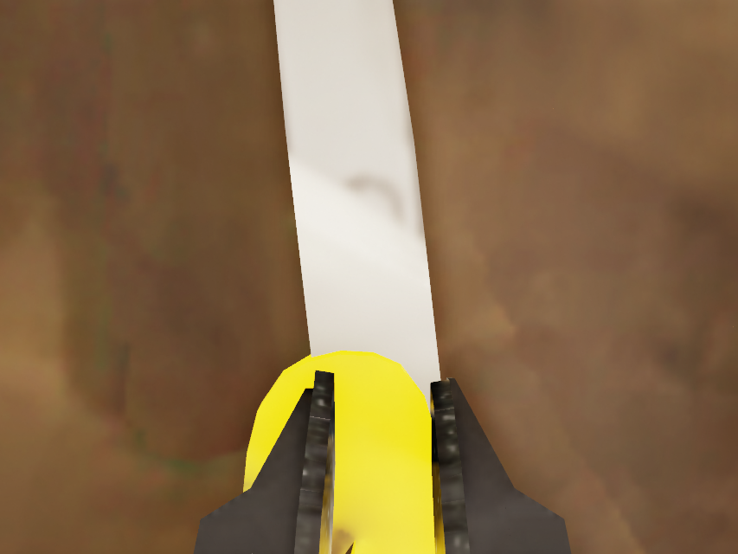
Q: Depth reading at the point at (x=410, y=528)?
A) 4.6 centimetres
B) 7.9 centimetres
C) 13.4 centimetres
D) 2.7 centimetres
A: C) 13.4 centimetres
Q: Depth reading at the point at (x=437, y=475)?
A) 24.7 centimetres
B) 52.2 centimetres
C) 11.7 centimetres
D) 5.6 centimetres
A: C) 11.7 centimetres
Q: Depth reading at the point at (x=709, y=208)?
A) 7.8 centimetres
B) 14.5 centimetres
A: B) 14.5 centimetres
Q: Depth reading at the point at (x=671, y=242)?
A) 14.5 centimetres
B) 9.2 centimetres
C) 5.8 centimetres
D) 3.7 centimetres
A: A) 14.5 centimetres
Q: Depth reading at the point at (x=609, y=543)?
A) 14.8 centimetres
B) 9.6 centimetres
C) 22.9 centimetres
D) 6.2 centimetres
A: A) 14.8 centimetres
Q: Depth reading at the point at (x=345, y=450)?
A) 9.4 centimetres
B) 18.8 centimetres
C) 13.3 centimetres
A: C) 13.3 centimetres
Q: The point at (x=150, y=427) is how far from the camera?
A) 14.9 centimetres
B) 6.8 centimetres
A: A) 14.9 centimetres
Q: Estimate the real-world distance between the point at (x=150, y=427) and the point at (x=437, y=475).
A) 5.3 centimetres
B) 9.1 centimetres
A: A) 5.3 centimetres
